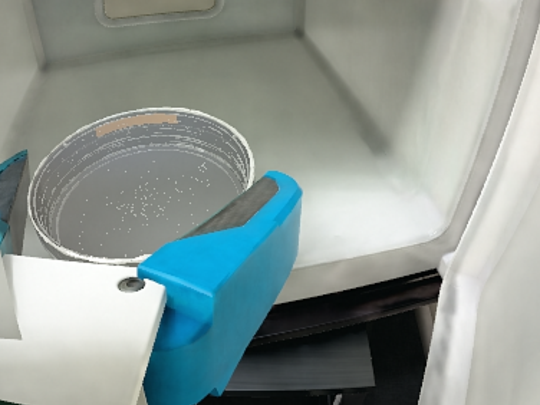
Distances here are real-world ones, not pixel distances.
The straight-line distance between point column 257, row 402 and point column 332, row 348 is 17.6 cm.
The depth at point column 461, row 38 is 18.6 cm.
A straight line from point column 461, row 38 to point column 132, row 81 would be 27.6 cm long.
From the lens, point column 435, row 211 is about 23.9 cm away.
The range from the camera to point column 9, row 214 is 13.6 cm.
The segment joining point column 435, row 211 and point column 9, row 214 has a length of 21.2 cm.
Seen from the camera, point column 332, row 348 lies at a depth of 26.2 cm.
